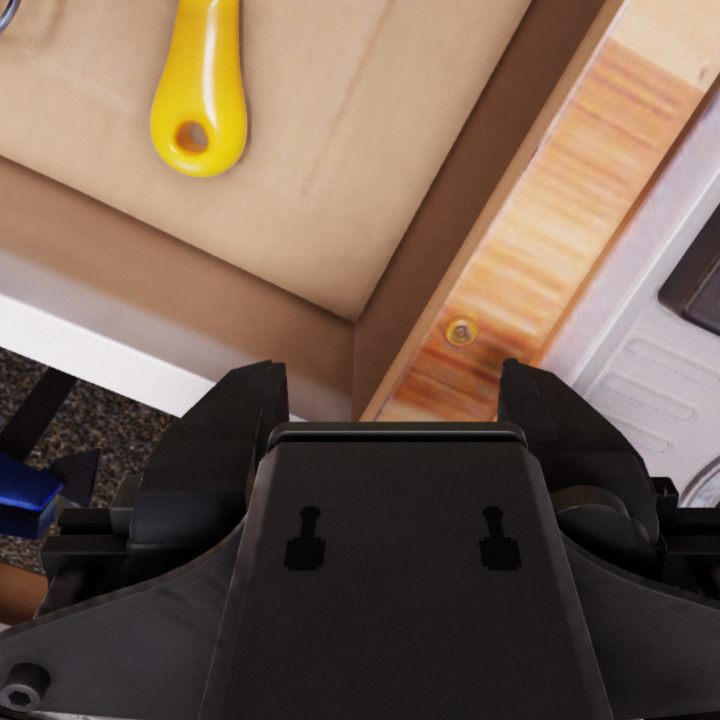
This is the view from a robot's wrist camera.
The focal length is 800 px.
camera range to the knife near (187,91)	21.9 cm
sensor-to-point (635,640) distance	9.4 cm
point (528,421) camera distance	12.5 cm
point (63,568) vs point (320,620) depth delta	5.3 cm
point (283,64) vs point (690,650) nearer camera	Point (690,650)
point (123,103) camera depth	23.7 cm
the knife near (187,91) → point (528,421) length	14.6 cm
